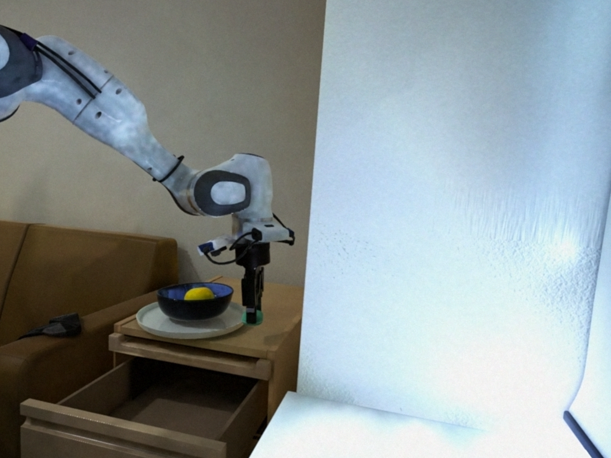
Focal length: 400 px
(1) What is the distance between the camera and the spot at (104,139)?
Solution: Approx. 66.8 cm.
(2) What is the distance between the camera and the dark grey socks seen at (56,326)?
Solution: Approx. 93.9 cm.
(3) What is the distance between the camera and the spot at (23,91)?
Solution: Approx. 57.4 cm.
(4) What is the distance between the camera and the dark blue bowl seen at (199,311)?
Solution: Approx. 91.1 cm.
(5) What is the distance between the camera and the spot at (137,314)?
Solution: Approx. 94.6 cm.
(6) What is the distance between the camera and the spot at (262,450)?
Solution: Approx. 46.2 cm.
(7) For the spot at (243,174) and the spot at (75,230), which is farther from the camera?
Solution: The spot at (75,230).
(8) How far away does the spot at (201,92) sit from the point where this was shot?
Solution: Approx. 145.0 cm.
